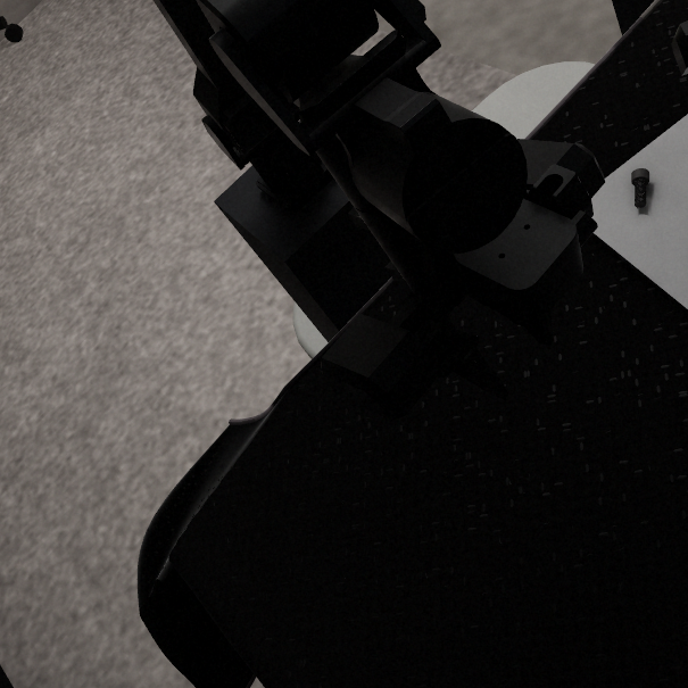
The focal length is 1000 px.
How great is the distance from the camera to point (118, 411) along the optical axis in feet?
6.848

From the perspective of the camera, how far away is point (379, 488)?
2.362 ft

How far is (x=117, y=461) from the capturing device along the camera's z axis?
6.583 feet

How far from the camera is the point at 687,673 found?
56.0 centimetres

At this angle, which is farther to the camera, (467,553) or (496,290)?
(467,553)

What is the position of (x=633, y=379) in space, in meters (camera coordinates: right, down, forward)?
(0.195, 0.024, 0.679)

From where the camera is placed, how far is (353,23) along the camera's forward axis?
17.66 inches

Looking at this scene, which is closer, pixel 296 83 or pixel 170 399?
pixel 296 83

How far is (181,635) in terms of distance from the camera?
0.938 meters

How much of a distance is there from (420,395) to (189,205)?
1933 mm

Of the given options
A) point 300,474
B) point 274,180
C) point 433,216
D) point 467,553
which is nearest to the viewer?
point 433,216

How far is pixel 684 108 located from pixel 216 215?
5.308ft

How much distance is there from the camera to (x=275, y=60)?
44.0cm

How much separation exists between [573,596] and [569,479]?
8.0cm

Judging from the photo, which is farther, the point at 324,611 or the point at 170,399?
the point at 170,399

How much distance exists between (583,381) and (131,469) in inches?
56.24

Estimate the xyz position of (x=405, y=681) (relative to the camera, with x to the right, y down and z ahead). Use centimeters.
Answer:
(3.9, 21.4, 62.9)

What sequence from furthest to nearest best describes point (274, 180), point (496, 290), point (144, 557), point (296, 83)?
point (274, 180)
point (144, 557)
point (496, 290)
point (296, 83)

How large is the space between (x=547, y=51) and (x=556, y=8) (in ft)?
0.427

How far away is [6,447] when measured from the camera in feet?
7.163

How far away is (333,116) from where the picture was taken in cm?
44.4

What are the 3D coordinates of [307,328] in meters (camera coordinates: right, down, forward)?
(-0.057, -0.025, 1.553)

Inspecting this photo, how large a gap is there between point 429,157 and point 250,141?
0.455 m
